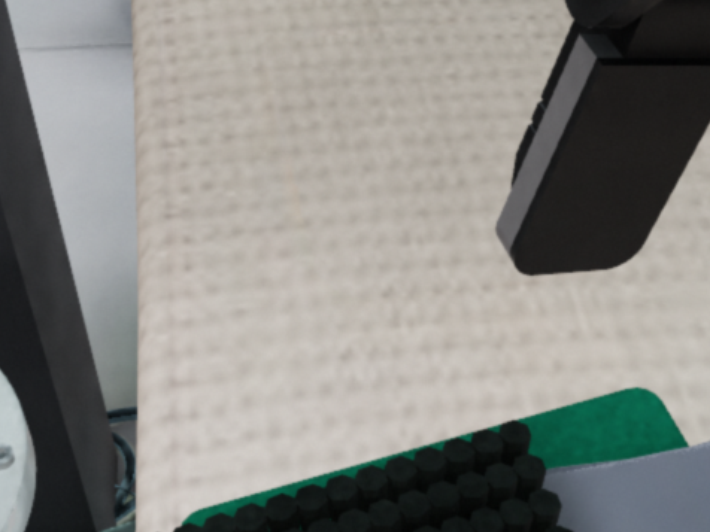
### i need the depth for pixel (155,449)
approx. 37.8 cm

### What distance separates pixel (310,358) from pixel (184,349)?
approx. 3.9 cm

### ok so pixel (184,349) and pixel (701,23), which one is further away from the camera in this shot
pixel (184,349)

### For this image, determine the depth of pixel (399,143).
approx. 46.1 cm

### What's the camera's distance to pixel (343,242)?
approx. 43.0 cm

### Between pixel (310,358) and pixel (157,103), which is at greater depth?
pixel (157,103)

